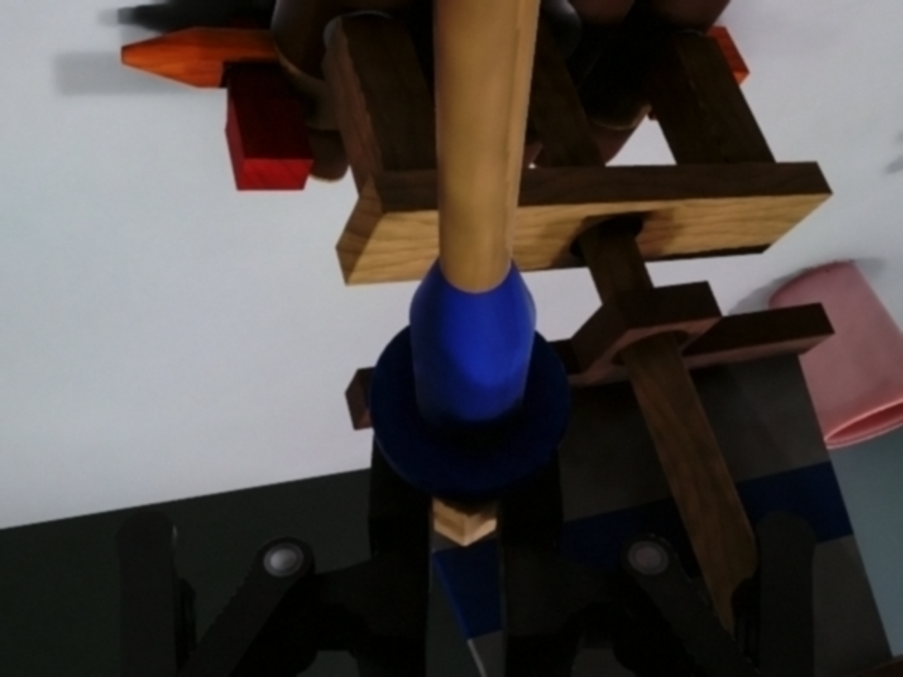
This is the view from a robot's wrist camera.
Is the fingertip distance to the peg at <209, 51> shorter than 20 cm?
yes

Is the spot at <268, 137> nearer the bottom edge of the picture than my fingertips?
no

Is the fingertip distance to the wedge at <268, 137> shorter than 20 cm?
yes

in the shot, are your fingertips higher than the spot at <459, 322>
no

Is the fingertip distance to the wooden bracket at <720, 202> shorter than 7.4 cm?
no

